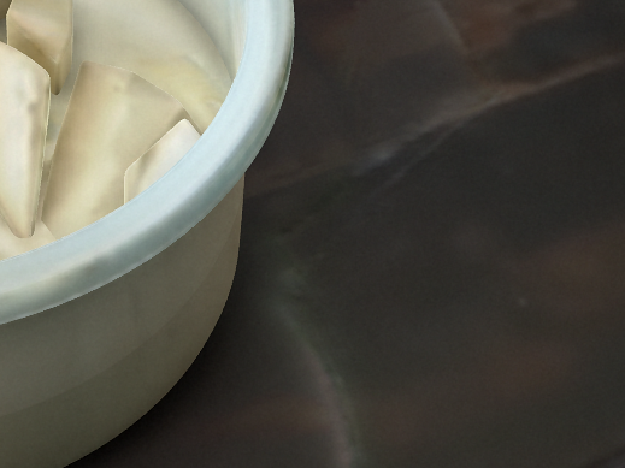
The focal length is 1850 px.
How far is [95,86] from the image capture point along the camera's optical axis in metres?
0.543

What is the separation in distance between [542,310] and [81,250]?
0.602 feet

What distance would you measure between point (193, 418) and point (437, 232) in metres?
0.107

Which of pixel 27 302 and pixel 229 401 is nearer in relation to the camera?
pixel 27 302

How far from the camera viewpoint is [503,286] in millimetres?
573

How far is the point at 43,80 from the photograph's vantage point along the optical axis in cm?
51.2

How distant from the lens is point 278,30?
49.5 centimetres

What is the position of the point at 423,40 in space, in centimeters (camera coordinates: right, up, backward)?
(3.9, 6.8, -64.7)

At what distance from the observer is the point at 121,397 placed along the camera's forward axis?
0.499 meters

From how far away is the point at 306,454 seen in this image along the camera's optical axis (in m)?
0.525

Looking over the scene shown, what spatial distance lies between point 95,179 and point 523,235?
0.147 meters

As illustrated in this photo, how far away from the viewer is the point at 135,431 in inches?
20.70

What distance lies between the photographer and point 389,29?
650 mm

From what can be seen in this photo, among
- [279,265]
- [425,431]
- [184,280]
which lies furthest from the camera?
[279,265]

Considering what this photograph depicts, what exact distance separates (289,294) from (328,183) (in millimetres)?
49

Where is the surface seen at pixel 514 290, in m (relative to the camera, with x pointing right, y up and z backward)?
(0.062, -0.017, -0.572)

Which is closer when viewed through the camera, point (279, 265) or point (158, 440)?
point (158, 440)

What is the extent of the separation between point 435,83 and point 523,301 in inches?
3.88

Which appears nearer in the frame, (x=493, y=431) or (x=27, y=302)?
(x=27, y=302)

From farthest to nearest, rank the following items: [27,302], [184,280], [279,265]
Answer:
[279,265] → [184,280] → [27,302]

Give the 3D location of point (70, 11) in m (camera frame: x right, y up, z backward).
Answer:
(-0.072, 0.066, -0.545)

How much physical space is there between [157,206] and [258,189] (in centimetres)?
14.9

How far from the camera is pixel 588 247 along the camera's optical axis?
58.7cm
